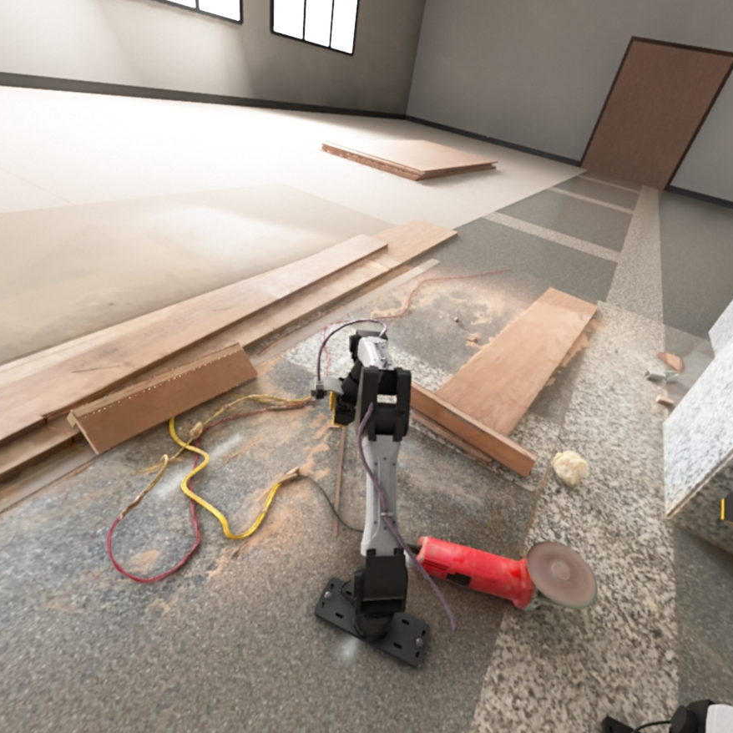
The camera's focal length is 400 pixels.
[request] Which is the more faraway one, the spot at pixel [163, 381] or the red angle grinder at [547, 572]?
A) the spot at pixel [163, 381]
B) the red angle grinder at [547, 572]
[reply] A
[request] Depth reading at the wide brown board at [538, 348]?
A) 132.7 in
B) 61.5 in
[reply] B
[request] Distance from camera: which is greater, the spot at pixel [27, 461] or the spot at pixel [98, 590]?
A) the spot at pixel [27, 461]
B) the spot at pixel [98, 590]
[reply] A
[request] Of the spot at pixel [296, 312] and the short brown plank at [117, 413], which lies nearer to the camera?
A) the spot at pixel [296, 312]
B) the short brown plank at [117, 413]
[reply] B
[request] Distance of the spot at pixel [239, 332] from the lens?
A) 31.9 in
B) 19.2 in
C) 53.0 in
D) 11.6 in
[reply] C
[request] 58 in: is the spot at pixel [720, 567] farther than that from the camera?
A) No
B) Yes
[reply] A
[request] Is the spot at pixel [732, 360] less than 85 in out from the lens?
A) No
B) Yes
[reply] B
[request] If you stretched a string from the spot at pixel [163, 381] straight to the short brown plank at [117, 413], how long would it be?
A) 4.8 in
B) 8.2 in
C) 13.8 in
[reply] A
